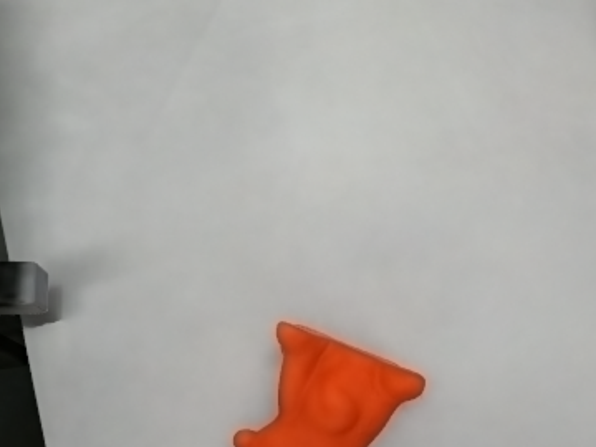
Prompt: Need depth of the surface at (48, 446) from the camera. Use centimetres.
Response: ~23.0 centimetres

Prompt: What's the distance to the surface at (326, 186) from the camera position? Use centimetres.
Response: ~29.5 centimetres

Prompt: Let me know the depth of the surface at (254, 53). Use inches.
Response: ~13.3 inches

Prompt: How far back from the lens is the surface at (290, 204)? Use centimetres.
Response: ~28.9 centimetres

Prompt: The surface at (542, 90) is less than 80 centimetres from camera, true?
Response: Yes

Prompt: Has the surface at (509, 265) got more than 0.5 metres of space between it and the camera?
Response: No

